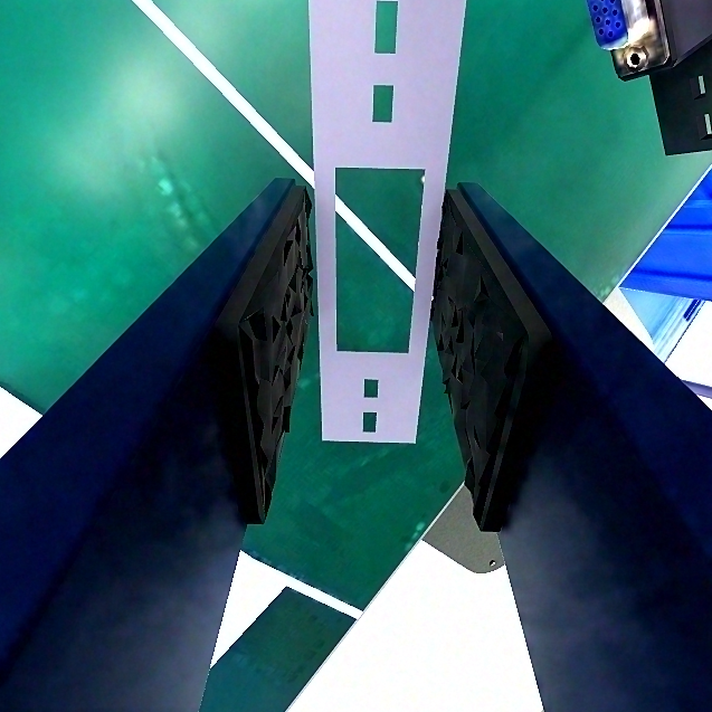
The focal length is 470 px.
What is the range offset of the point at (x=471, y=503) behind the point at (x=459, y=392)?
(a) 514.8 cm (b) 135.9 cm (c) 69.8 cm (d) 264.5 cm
(c)

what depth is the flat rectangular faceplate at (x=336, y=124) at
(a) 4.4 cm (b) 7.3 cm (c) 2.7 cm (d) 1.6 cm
(b)

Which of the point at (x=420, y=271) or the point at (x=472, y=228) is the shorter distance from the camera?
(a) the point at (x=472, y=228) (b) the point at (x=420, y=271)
(a)

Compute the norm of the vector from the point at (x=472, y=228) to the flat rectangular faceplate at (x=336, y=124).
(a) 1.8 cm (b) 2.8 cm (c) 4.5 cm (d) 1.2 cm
(b)

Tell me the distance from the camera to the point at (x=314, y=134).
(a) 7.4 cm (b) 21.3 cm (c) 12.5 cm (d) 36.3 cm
(a)

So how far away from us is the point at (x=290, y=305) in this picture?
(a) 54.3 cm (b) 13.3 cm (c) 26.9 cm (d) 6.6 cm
(d)

